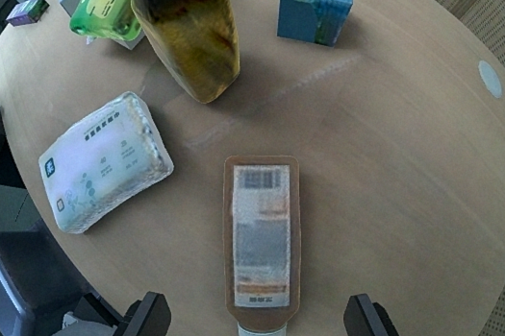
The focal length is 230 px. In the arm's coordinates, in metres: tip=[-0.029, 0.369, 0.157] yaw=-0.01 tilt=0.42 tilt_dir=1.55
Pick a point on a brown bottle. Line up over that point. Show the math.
Brown bottle: pixel (263, 249)
Where the gripper would land: (258, 269)
Gap right in the picture ≈ 0.003 m
Gap up in the picture ≈ 0.015 m
Picture right, in the arm's axes = (cos(yaw), sin(yaw)) = (cos(-0.01), sin(-0.01)) = (1.000, -0.010)
Picture up, in the arm's axes = (-sin(yaw), cos(yaw)) = (0.010, 1.000)
Move = gap right × picture right + gap up × picture up = 0.003 × (1.000, -0.010) + 0.015 × (0.010, 1.000) = (0.003, 0.015) m
Target = tip + move = (-0.029, 0.369) + (0.003, 0.015) = (-0.026, 0.384) m
Length of the move = √(0.003² + 0.015²) = 0.015 m
Lined up already (within 0.02 m)? 0.015 < 0.02, so yes
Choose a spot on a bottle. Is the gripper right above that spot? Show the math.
Bottle: pixel (166, 2)
Where the gripper would land: (258, 269)
Gap right in the picture ≈ -0.053 m
Gap up in the picture ≈ 0.154 m
Picture right, in the arm's axes = (cos(yaw), sin(yaw)) = (cos(-0.01), sin(-0.01)) = (1.000, -0.010)
Picture up, in the arm's axes = (-sin(yaw), cos(yaw)) = (0.010, 1.000)
Move = gap right × picture right + gap up × picture up = -0.053 × (1.000, -0.010) + 0.154 × (0.010, 1.000) = (-0.051, 0.155) m
Target = tip + move = (-0.029, 0.369) + (-0.051, 0.155) = (-0.080, 0.524) m
Length of the move = √((-0.051)² + 0.155²) = 0.163 m
Lined up (within 0.02 m)? 0.163 ≥ 0.02, so no
